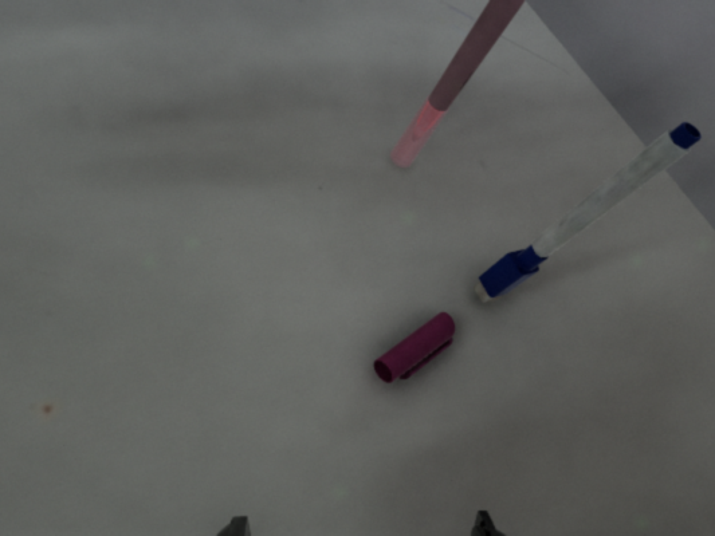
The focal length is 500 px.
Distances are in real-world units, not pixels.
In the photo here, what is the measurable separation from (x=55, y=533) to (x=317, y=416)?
88mm

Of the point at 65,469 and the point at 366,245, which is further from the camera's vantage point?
the point at 366,245

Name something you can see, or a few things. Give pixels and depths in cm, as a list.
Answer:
- blue pen cap (521, 271): 22.1 cm
- clear pink pen cap (428, 123): 24.8 cm
- white pen (628, 181): 17.6 cm
- magenta pen cap (419, 346): 20.6 cm

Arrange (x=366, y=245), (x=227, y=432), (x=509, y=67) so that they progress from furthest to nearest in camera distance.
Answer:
(x=509, y=67), (x=366, y=245), (x=227, y=432)

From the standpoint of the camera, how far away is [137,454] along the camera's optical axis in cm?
15.7

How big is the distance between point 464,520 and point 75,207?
0.627 feet

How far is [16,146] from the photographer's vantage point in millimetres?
193

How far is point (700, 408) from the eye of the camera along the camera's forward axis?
27.0cm

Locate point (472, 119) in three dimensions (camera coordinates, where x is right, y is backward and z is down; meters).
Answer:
(0.074, -0.324, -0.096)

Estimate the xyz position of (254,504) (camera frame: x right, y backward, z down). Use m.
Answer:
(-0.034, -0.163, 0.078)

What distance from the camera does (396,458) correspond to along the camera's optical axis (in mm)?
190

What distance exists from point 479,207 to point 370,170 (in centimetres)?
6.7

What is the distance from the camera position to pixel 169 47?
253 mm

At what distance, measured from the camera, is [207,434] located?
0.168m

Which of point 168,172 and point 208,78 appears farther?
point 208,78

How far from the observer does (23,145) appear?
0.194 m

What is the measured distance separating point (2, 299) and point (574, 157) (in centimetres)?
33.8

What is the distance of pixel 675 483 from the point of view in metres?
0.237
